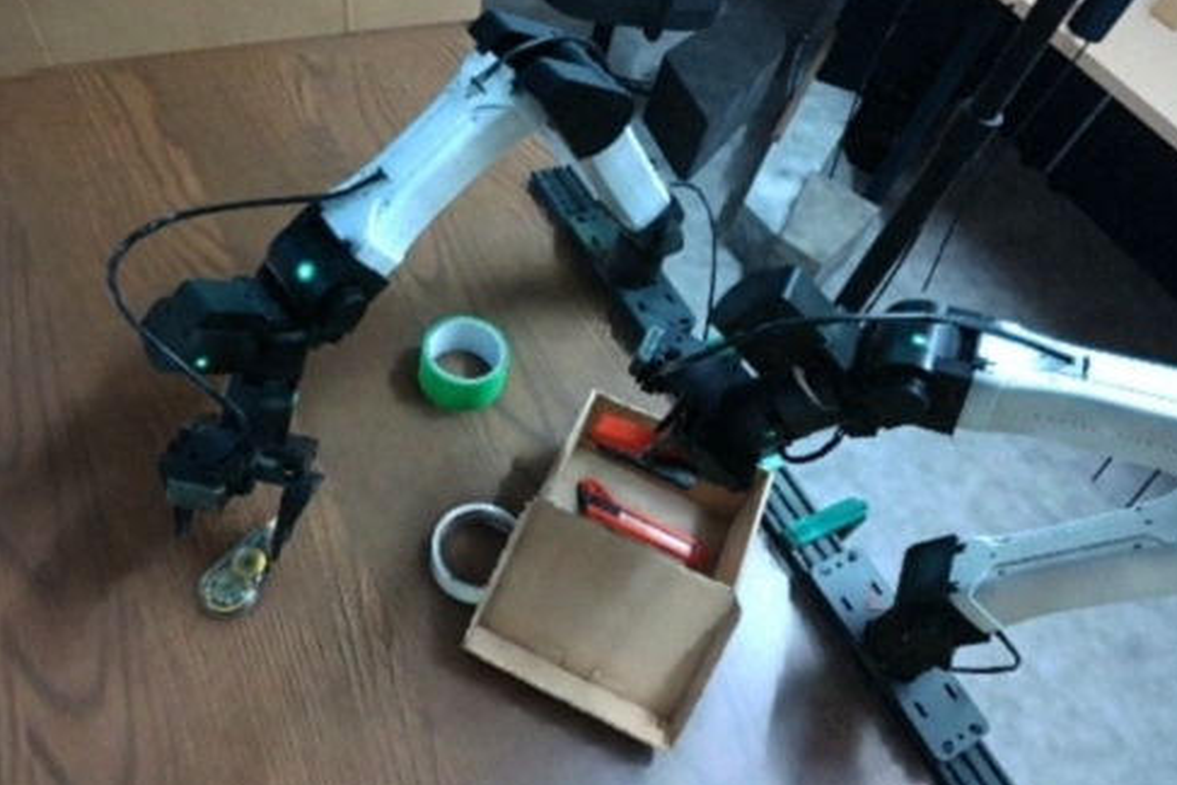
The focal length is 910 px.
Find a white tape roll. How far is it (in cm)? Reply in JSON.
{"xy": [506, 522], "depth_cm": 87.0}
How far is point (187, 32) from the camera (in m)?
1.19
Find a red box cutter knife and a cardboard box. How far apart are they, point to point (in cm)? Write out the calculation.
Red box cutter knife: pixel (690, 551), depth: about 90.3 cm
Cardboard box: pixel (651, 624), depth: about 79.3 cm
Difference in the image plane: about 6.6 cm
Depth difference = 90.3 - 79.3 = 11.0 cm
Total distance = sqrt(difference in the image plane^2 + depth difference^2) = sqrt(6.6^2 + 11.0^2) = 12.8 cm
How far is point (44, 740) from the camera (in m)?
0.70
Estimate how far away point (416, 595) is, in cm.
83.0
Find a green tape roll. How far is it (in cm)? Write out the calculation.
Pixel: (467, 329)
Opposite edges: (455, 410), (471, 316)
Apparent size = sqrt((471 - 455)^2 + (410 - 316)^2) = 95 px
True size: about 10.2 cm
Depth = focal length * true size / apparent size = 910 * 10.2 / 95 = 97.7 cm
